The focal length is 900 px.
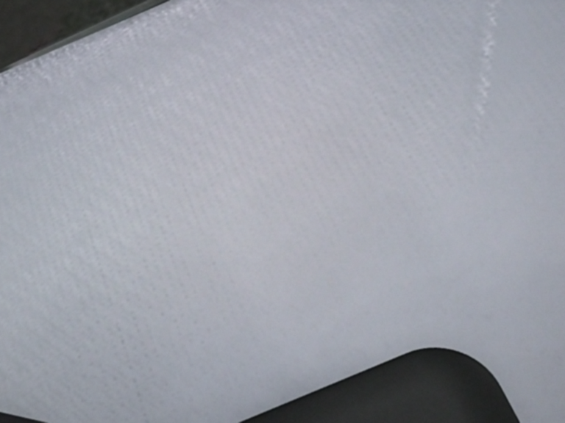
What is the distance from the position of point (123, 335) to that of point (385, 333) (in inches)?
2.38

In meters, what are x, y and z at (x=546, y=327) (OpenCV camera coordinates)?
(0.056, 0.025, 0.193)

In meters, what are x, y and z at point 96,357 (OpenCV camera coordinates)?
(-0.043, 0.034, 0.207)

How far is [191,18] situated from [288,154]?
5.8 centimetres

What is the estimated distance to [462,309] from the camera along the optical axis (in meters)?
0.198

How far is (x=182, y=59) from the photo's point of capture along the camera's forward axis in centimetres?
25.0

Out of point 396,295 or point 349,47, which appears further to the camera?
point 349,47

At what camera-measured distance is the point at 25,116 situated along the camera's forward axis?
250 millimetres

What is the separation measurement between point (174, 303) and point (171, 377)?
0.018 metres

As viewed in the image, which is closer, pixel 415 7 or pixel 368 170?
pixel 368 170

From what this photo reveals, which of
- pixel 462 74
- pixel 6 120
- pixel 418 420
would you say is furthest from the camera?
pixel 6 120

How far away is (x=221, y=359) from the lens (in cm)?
20.2

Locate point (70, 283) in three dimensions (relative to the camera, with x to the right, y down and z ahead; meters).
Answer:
(-0.052, 0.018, 0.219)

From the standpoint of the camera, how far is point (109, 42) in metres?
0.258

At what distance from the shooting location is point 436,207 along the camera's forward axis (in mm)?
212

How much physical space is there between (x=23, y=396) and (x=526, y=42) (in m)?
0.151

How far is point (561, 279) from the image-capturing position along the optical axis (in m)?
0.198

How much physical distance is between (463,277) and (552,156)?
0.038 meters

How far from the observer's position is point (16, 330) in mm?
214

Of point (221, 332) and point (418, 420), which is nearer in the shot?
point (418, 420)

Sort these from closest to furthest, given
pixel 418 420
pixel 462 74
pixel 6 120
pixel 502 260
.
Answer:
pixel 418 420 < pixel 502 260 < pixel 462 74 < pixel 6 120

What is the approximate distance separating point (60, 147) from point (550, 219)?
12.7 centimetres

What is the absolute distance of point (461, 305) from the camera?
0.199 metres
